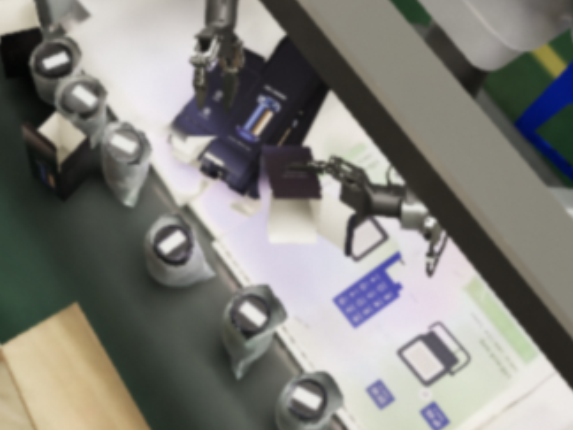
How far off is the open black carton at (69, 147) from whoever took this picture? Reply in plain English.
=> The open black carton at (69, 147) is at a depth of 227 centimetres.
What's the range from the camera to the bagged cylinder at (163, 262)? Reply in plain English.
=> The bagged cylinder at (163, 262) appears at a camera distance of 211 centimetres.
Distance of the point at (520, 314) relative to the open black carton at (69, 147)? Reply in plain English.
=> The point at (520, 314) lies at a distance from the open black carton at (69, 147) of about 98 centimetres.
The point at (407, 174) further away than the point at (198, 234)? Write 1 for yes and 0 for no.
=> 0
From where this photo was taken, how far away is the point at (23, 202)? Reply in plain English.
=> The estimated depth of the point at (23, 202) from the camera is 225 centimetres.
What depth would a depth sensor at the camera report for the point at (62, 110)? Reply in plain English.
=> Measured from the camera, the point at (62, 110) is 217 centimetres away.
From this vantage point, how far off is the point at (160, 181)? Reply in plain English.
=> In camera coordinates, the point at (160, 181) has a depth of 229 centimetres.
